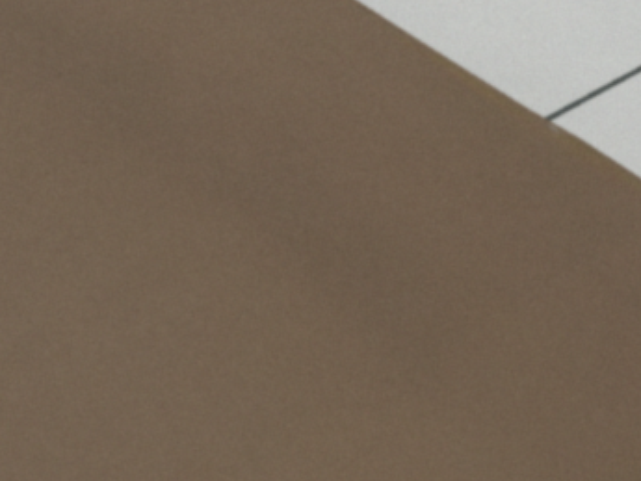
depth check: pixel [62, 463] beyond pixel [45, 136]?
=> No
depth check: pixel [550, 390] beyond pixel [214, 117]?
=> No
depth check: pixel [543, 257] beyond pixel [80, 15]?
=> No
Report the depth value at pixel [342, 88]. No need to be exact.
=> 45 cm
